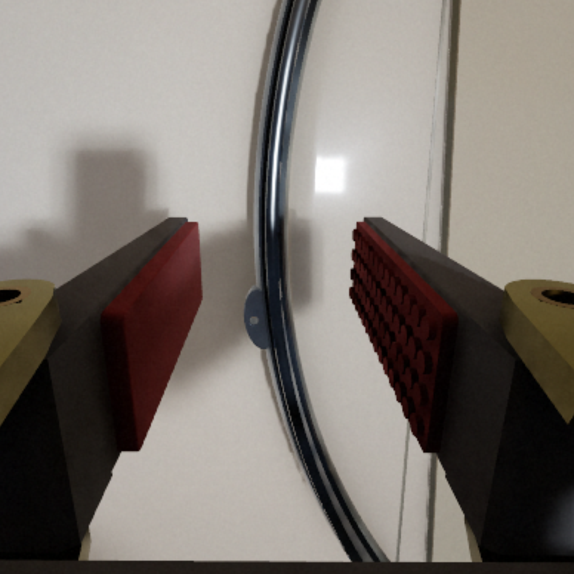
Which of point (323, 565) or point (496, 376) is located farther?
point (496, 376)

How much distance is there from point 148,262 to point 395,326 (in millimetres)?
43

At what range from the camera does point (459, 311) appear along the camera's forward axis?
0.05 metres

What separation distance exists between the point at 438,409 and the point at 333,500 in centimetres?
14.5

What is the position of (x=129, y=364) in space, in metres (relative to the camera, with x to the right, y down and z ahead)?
(-0.021, 0.010, 0.054)

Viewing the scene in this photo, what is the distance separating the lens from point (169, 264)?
0.07 meters

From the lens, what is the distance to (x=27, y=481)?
0.143 ft

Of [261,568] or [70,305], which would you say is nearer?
[261,568]

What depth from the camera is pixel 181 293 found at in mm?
85

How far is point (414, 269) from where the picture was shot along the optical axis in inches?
2.70

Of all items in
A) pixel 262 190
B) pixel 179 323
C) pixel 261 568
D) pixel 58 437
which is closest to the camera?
pixel 261 568

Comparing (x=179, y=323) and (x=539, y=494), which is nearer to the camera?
(x=539, y=494)

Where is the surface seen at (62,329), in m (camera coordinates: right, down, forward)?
(-0.025, 0.005, 0.045)

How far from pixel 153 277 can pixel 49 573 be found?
47 mm

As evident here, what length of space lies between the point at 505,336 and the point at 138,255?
57mm

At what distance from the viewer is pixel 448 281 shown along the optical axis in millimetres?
62

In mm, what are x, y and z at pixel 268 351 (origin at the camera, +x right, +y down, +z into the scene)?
(-8, 26, 173)

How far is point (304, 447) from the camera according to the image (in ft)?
0.56

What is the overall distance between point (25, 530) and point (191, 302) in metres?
0.06

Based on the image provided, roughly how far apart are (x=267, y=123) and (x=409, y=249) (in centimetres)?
9.3

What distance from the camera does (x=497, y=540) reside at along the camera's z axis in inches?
1.92

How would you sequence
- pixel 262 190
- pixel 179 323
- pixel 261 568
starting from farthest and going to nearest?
pixel 262 190 → pixel 179 323 → pixel 261 568

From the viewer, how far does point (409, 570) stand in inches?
0.88
